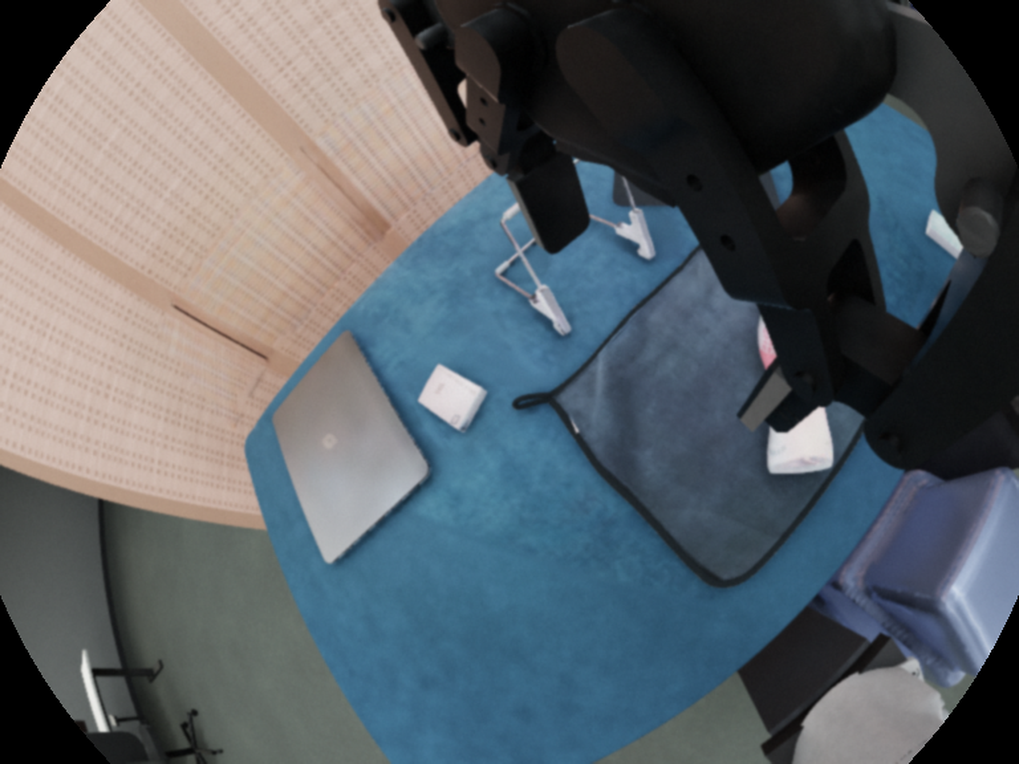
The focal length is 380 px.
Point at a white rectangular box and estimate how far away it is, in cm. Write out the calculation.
Position in the image: (442, 397)
Opposite edges: (440, 417), (463, 377)
Size in the image = √((463 - 440)² + (417 - 377)²) = 46 px
Actual size ≈ 5.4 cm
Depth = focal length × actual size / size in the image = 380 × 5.4 / 46 = 44.6 cm
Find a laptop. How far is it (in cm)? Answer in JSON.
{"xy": [339, 398], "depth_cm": 52.4}
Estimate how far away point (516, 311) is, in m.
0.477
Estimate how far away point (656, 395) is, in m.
0.372
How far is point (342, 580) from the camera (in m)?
0.435
